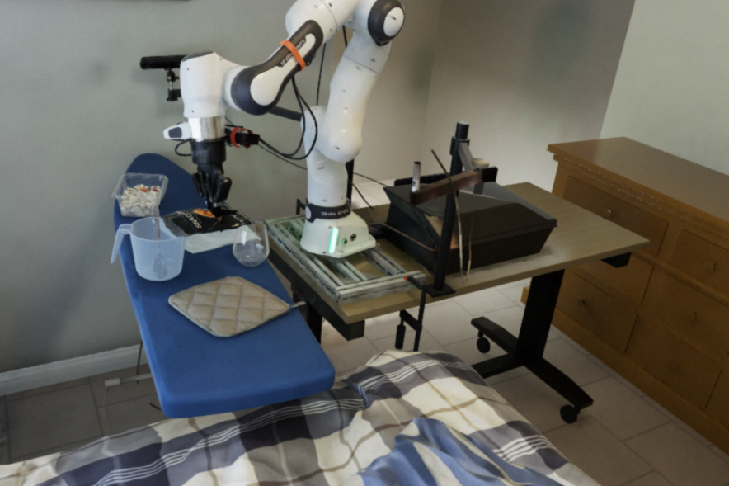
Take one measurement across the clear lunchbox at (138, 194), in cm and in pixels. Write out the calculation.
Physical size ≈ 13.6 cm
Opposite edges: (112, 193), (163, 196)
Apparent size = √((163 − 112)² + (196 − 193)²) = 51 px
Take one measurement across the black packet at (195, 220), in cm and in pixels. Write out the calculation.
Physical size ≈ 18.4 cm
Opposite edges: (165, 225), (244, 214)
Apparent size = √((244 − 165)² + (225 − 214)²) = 80 px
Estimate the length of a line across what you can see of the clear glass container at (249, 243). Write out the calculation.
Physical size ≈ 8.9 cm
Opposite edges: (233, 243), (268, 243)
Apparent size = 268 − 233 = 35 px
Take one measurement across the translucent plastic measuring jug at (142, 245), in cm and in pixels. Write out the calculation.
Physical size ≈ 15.9 cm
Opposite edges: (114, 240), (183, 254)
Apparent size = √((183 − 114)² + (254 − 240)²) = 70 px
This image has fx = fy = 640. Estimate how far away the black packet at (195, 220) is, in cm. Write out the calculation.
Distance from the camera = focal length × physical size ÷ apparent size = 640 × 18.4 ÷ 80 = 147.2 cm
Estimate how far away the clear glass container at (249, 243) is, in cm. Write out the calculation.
Distance from the camera = focal length × physical size ÷ apparent size = 640 × 8.9 ÷ 35 = 162.7 cm
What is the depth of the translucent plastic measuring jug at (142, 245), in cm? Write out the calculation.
Distance from the camera = focal length × physical size ÷ apparent size = 640 × 15.9 ÷ 70 = 145.4 cm
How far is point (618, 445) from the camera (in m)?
2.453
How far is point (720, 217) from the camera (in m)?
2.315
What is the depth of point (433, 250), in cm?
180.5
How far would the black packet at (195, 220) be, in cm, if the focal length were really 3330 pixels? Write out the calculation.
Distance from the camera = focal length × physical size ÷ apparent size = 3330 × 18.4 ÷ 80 = 765.9 cm
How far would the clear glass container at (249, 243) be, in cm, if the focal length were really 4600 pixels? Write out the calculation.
Distance from the camera = focal length × physical size ÷ apparent size = 4600 × 8.9 ÷ 35 = 1169.7 cm
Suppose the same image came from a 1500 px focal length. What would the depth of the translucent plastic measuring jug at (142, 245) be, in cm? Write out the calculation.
Distance from the camera = focal length × physical size ÷ apparent size = 1500 × 15.9 ÷ 70 = 340.7 cm
